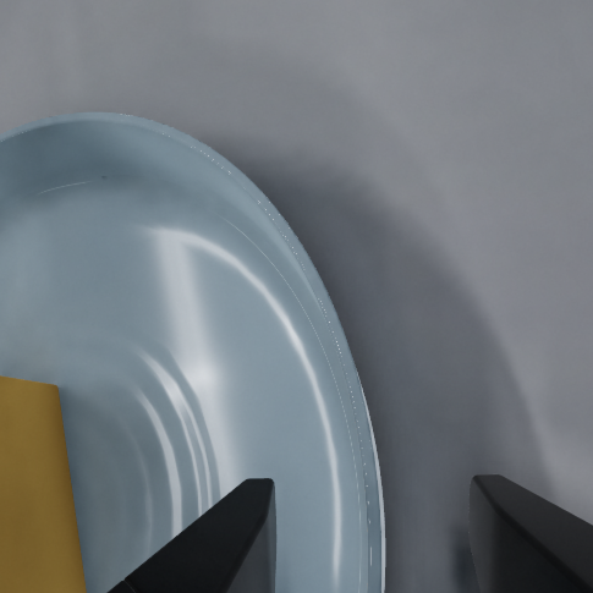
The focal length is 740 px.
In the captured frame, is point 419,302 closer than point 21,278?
Yes

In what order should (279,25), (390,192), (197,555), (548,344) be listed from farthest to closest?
(279,25) > (390,192) > (548,344) > (197,555)

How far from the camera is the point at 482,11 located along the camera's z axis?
0.146 m

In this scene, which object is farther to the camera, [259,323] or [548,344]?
[259,323]

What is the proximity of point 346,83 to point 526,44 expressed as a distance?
0.126 feet

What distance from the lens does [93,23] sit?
0.214 m

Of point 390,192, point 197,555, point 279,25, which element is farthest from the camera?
point 279,25

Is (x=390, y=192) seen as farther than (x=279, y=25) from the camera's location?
No

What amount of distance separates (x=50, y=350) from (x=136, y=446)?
1.51 inches

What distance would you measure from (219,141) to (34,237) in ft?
0.187

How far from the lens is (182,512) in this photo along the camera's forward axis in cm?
14.8

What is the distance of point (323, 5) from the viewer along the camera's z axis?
169mm

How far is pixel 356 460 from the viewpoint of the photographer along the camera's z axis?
129mm

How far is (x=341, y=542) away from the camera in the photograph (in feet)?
0.421

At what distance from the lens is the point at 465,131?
5.58 inches

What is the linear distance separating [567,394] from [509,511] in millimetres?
39

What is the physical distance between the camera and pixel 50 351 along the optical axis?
0.179 metres

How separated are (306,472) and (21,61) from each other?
0.166m

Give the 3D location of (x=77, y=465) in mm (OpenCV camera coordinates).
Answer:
(-49, 38, 166)

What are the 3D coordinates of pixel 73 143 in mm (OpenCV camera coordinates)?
(-52, -36, 173)

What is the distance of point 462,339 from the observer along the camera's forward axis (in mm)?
132

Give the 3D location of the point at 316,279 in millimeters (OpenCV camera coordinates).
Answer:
(3, -3, 121)

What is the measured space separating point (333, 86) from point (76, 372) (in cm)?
8.8
